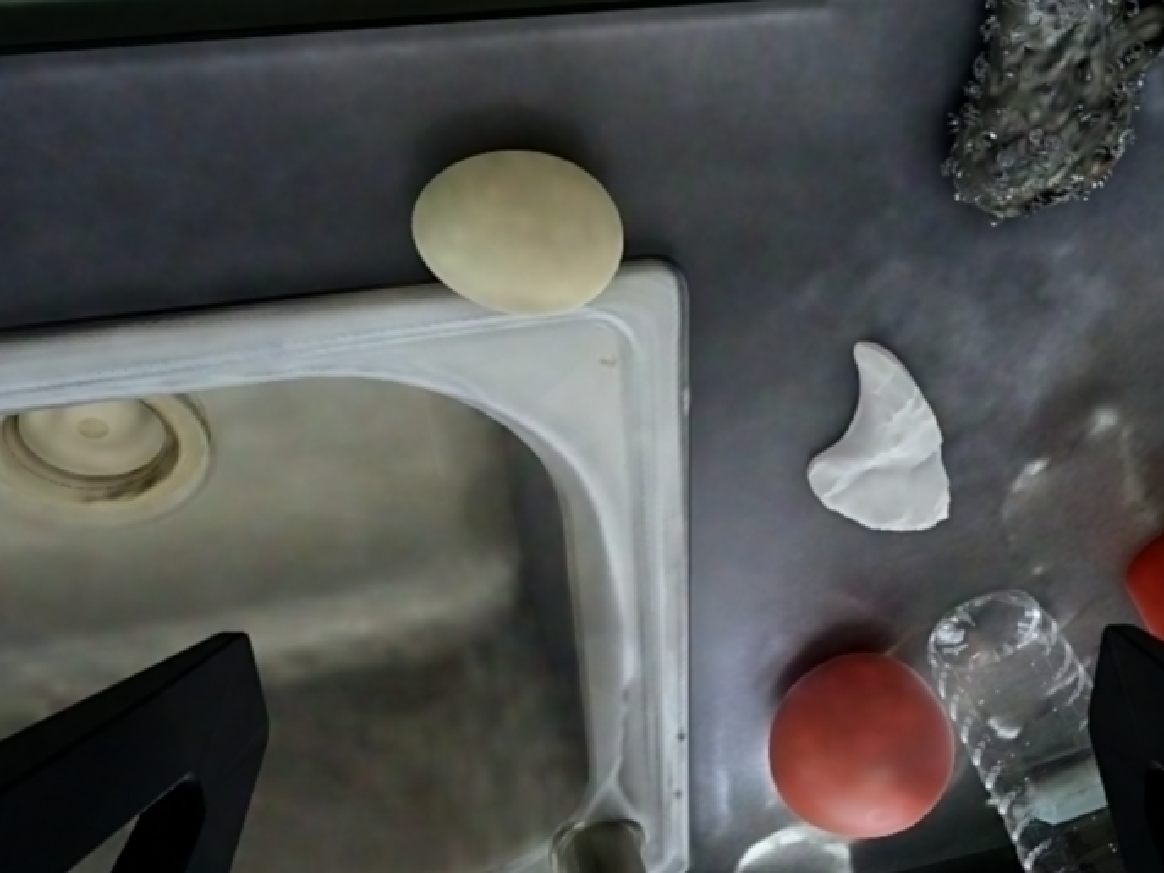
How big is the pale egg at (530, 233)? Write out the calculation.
Actual size ≈ 5.3 cm
Edge pixels: (413, 233), (622, 233)
Size in pixels = 622 − 413 = 209 px
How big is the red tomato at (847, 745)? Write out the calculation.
Actual size ≈ 7.8 cm
Edge pixels: (768, 745), (954, 745)
Size in pixels = 954 − 768 = 186 px
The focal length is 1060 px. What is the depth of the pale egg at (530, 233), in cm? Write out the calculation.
Distance from the camera = focal length × actual size / size in pixels = 1060 × 5.3 / 209 = 26.9 cm
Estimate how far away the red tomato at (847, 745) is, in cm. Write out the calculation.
Distance from the camera = focal length × actual size / size in pixels = 1060 × 7.8 / 186 = 44.5 cm
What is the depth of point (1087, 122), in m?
0.302
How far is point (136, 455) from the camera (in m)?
0.515
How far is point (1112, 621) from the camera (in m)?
0.518
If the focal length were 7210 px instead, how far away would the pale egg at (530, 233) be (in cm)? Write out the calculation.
Distance from the camera = focal length × actual size / size in pixels = 7210 × 5.3 / 209 = 182.8 cm
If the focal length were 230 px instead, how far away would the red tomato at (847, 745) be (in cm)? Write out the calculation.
Distance from the camera = focal length × actual size / size in pixels = 230 × 7.8 / 186 = 9.6 cm
